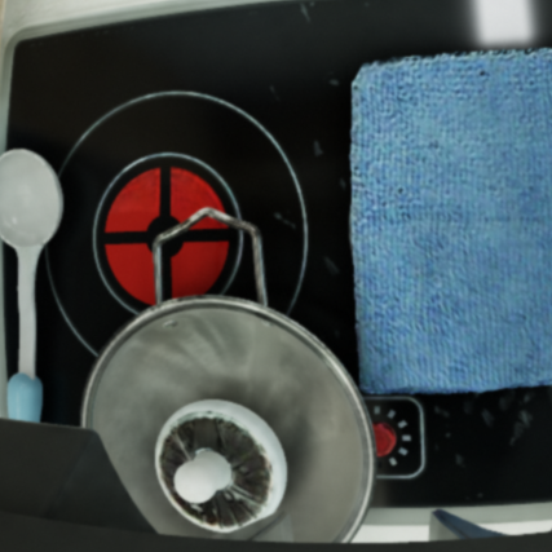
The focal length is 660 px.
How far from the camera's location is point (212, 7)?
0.754 feet

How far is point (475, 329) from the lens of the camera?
20.0cm

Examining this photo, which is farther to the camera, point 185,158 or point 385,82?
point 185,158

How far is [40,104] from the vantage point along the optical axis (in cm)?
25.2

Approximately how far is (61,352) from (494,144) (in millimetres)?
179

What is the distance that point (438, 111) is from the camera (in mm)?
201

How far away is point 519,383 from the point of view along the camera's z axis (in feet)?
0.64

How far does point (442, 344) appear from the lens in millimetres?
202

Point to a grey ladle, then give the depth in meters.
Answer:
(30, 202), 0.252 meters

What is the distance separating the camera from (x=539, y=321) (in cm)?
19.5

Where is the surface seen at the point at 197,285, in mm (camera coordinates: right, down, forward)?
(-28, 3, 233)

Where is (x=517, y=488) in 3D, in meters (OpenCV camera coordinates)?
(0.079, 0.074, 0.205)

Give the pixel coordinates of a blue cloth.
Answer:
[504,222]

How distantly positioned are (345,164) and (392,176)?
20 mm

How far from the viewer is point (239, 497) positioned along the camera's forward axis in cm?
20.5

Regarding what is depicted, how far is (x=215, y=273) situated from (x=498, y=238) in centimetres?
9.8

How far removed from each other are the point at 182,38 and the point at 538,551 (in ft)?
0.75
